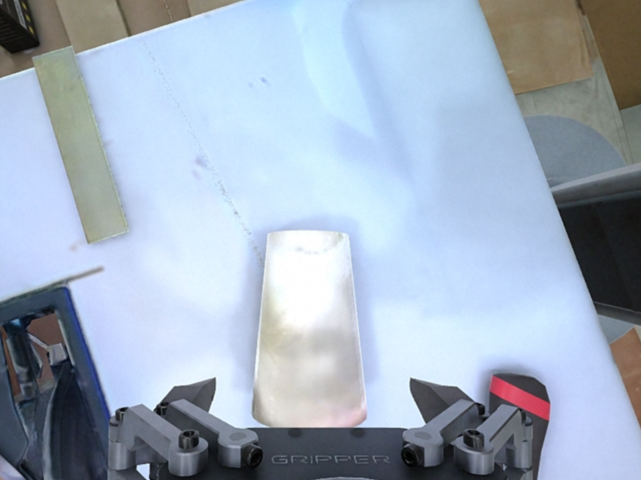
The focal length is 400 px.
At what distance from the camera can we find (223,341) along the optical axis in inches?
11.72

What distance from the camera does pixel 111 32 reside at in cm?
103.6

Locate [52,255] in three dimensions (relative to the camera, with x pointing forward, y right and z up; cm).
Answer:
(29.1, -20.2, -1.1)

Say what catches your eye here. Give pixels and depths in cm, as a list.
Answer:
- cup (309, 347): 23.5 cm

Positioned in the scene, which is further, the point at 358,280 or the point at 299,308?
the point at 358,280

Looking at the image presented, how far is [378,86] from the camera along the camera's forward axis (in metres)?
0.317

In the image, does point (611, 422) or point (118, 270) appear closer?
point (118, 270)

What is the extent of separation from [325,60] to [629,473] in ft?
1.295

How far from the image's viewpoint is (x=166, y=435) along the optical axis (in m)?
0.110

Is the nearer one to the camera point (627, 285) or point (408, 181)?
point (408, 181)

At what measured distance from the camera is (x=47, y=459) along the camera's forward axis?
0.252 m

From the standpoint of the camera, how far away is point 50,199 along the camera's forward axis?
29.3 cm

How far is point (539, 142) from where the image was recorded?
89.0 centimetres

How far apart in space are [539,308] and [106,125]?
1.191 feet

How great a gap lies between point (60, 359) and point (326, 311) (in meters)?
0.218

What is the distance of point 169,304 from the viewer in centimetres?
29.6

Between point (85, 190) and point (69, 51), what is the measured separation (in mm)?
109

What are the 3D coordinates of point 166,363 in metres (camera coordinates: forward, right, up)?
(0.294, -0.115, -0.093)
